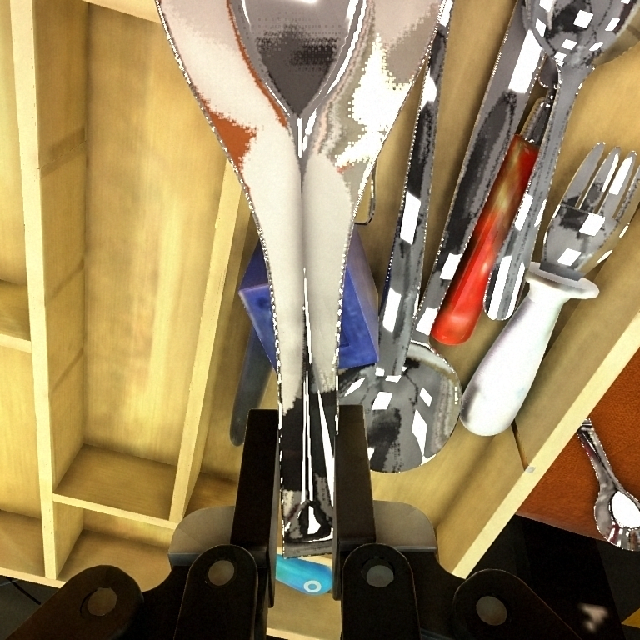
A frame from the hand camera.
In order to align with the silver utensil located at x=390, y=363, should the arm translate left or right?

right

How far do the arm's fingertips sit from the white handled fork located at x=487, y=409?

13.0 cm

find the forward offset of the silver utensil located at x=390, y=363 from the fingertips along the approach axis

8.7 cm

